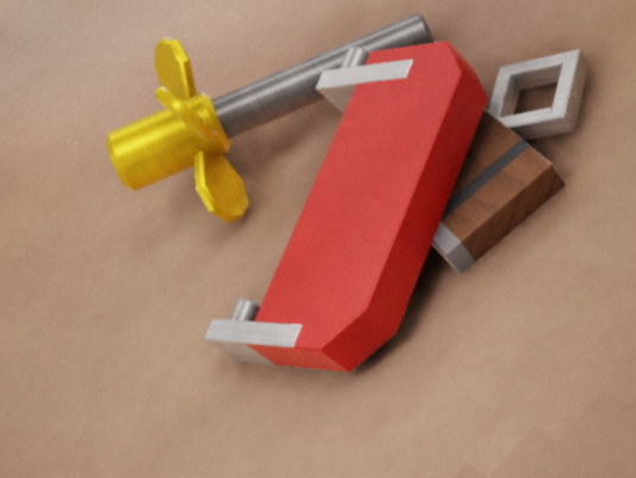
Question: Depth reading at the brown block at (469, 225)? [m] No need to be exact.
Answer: It's roughly 0.27 m from the lens.

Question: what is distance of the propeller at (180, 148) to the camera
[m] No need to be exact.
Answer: The propeller at (180, 148) sits about 0.31 m away.

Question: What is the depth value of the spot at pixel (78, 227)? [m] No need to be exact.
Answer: Depth: 0.36 m.

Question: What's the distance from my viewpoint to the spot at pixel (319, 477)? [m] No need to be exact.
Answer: Roughly 0.26 m from the viewpoint.

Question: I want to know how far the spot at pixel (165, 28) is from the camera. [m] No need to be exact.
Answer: 0.40 m, roughly.

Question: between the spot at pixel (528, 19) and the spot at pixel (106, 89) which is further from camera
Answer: The spot at pixel (106, 89) is more distant.

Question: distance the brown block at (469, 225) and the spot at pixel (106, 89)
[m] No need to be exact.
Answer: It comes to 0.16 m.

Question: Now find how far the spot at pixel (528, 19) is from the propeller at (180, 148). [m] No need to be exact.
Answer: About 0.08 m, straight-line.

